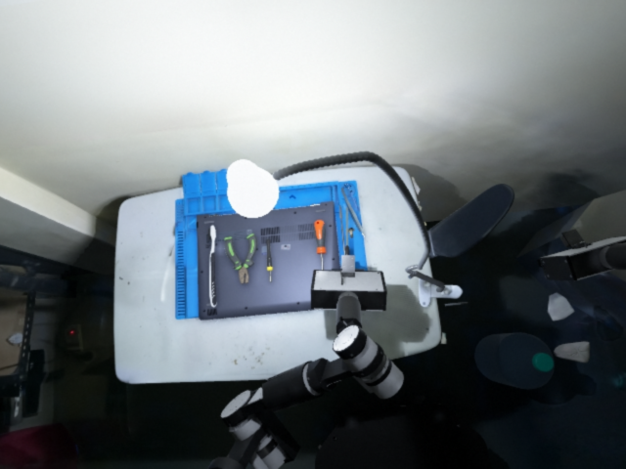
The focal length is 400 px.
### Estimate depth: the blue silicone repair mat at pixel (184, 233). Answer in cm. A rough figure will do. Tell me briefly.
Close to 100cm.

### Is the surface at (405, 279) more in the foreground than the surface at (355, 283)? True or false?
False

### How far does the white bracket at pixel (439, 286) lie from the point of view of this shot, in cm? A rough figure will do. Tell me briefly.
Depth: 86cm.

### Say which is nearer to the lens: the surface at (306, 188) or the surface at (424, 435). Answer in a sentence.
The closer one is the surface at (306, 188).

